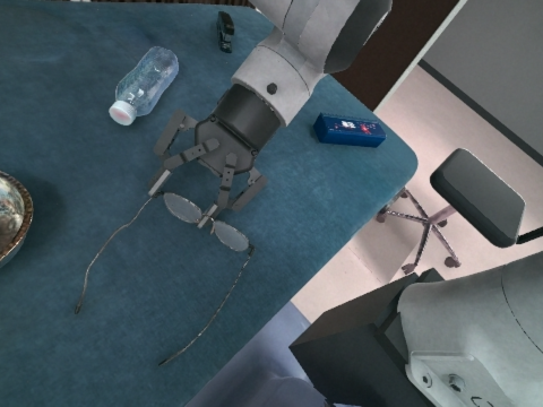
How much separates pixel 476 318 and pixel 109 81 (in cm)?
62.6

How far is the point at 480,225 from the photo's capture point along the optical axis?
114.9cm

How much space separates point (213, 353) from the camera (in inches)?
11.43

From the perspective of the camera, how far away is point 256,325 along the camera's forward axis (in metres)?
0.320

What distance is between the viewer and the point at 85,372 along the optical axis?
250mm

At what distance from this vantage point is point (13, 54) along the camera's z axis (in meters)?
0.420

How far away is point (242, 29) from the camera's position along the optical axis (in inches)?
28.07

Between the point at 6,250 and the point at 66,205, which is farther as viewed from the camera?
the point at 66,205

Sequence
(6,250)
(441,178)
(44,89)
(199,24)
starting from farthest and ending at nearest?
1. (441,178)
2. (199,24)
3. (44,89)
4. (6,250)

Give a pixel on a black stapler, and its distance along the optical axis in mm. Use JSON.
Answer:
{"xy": [224, 43], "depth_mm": 627}

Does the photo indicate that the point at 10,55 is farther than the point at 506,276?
Yes

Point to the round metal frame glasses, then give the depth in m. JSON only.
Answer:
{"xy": [186, 209], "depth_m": 0.338}

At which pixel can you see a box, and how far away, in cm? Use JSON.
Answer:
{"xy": [364, 131], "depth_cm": 56.5}

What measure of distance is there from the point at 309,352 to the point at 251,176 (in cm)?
43.0

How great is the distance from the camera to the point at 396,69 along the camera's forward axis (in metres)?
1.465

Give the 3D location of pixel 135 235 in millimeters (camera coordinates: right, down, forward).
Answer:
(-169, 40, 331)

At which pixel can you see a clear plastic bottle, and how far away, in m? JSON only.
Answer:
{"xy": [147, 74], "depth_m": 0.422}

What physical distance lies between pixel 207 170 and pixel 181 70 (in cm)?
25.5

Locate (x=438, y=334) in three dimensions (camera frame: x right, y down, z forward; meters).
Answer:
(0.203, 0.159, 0.313)

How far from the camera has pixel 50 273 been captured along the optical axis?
283 millimetres

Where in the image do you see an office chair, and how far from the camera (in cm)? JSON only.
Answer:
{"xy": [482, 195], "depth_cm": 123.1}

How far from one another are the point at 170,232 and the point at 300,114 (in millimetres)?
392
